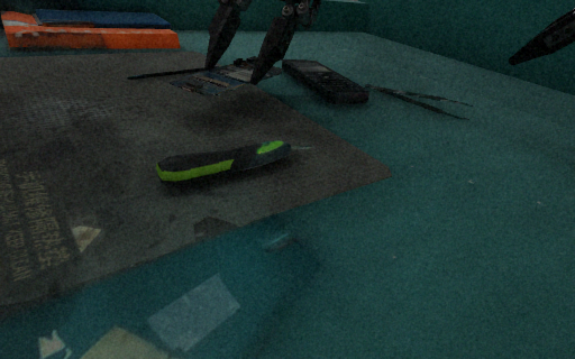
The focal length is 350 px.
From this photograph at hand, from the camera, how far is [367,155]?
0.27 m

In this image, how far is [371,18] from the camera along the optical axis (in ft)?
2.70

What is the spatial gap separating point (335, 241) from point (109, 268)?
0.355 feet

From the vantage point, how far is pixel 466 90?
493 mm

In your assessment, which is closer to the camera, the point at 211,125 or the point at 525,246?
the point at 525,246

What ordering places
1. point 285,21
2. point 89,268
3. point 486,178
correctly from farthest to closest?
point 285,21 > point 486,178 > point 89,268

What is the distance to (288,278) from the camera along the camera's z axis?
0.16 m

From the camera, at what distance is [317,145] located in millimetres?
278

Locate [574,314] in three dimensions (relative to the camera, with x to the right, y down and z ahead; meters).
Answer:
(0.135, 0.063, 0.162)

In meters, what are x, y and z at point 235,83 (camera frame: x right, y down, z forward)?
(-0.044, -0.081, 0.292)

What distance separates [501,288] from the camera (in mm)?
170

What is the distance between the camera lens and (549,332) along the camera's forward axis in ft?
0.50

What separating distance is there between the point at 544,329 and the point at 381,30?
78.2 centimetres

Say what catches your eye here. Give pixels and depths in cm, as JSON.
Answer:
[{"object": "blue rectangular slab", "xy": [96, 18], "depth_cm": 46.5}, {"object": "silver tweezers", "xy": [427, 97], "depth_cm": 39.0}, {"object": "blue circuit board", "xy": [204, 83], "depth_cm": 28.3}, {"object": "black keypad phone", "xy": [326, 84], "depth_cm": 37.2}, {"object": "orange packet", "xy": [27, 35], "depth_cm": 39.1}]

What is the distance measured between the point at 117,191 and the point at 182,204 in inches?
1.52

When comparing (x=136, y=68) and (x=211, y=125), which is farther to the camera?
(x=136, y=68)

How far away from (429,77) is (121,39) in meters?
0.44

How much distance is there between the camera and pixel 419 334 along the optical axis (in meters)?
0.14
